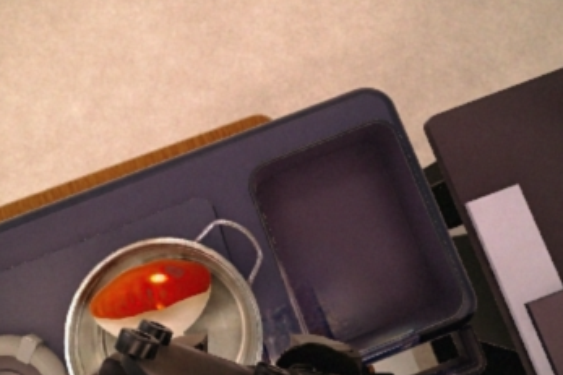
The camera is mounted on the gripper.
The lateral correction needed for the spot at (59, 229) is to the left.
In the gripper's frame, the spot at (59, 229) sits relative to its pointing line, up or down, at 6.5 cm up.
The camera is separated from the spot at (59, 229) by 27.3 cm.
